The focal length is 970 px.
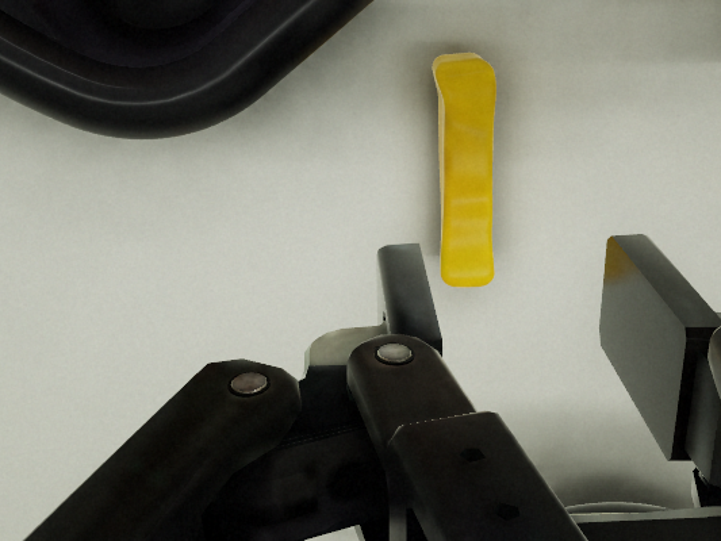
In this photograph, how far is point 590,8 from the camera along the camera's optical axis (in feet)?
0.685

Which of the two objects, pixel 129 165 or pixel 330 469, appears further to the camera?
pixel 129 165

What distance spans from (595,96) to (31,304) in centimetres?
13.9

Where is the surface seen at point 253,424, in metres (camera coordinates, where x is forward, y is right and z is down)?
(0.110, -0.012, 0.017)

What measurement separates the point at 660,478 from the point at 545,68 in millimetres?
116

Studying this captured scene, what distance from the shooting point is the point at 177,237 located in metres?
0.225

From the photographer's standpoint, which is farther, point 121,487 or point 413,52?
point 413,52

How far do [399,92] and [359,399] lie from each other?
111 mm

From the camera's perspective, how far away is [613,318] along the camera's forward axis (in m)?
0.165

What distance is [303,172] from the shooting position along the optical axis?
220 millimetres

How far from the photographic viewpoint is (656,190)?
22.6 centimetres

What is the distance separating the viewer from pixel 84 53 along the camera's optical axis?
18.2cm

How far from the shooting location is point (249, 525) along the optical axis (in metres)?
0.119

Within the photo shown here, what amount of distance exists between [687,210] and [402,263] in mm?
102

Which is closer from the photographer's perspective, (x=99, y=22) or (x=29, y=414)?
(x=99, y=22)

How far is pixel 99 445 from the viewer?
247 mm

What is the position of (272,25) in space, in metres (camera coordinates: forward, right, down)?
(0.176, -0.016, -0.044)

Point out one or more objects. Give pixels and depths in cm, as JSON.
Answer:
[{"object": "yellow toy fry", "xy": [452, 73], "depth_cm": 20.2}]
